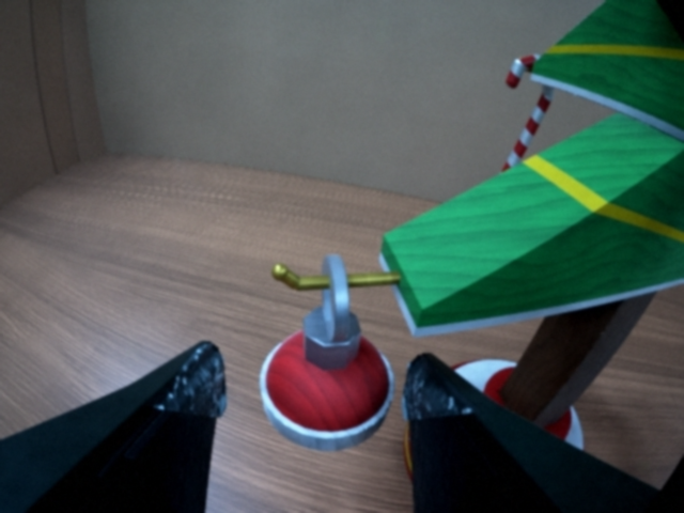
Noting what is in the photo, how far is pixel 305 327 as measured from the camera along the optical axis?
7.9 centimetres

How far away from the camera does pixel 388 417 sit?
19.3cm

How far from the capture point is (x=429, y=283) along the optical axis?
0.220ft

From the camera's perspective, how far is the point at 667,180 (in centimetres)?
5.8

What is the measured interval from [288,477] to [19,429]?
184 mm

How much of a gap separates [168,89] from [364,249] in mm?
416

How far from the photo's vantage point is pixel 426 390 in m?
0.08

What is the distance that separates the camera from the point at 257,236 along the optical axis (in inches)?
13.64

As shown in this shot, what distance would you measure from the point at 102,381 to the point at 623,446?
365 mm

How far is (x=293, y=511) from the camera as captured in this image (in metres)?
0.14

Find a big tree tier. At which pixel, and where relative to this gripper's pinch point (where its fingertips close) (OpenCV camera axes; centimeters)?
(529, 233), offset (4.5, -3.6, -3.3)

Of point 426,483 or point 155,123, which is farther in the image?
point 155,123

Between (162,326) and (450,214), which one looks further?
(162,326)

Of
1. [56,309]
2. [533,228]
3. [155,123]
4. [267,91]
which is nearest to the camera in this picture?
[533,228]

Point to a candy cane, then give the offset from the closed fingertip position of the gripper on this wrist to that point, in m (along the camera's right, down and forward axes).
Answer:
(517, 149), offset (0.092, -0.083, 0.052)

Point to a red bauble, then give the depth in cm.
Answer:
[336,408], 7.7 cm

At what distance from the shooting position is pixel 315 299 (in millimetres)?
276

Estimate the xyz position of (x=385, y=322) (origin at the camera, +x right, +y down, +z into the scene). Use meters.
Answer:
(0.033, 0.050, 0.261)

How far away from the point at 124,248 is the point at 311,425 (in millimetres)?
323

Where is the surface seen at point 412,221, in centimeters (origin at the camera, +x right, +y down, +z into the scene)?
(1.7, -0.8, 8.3)
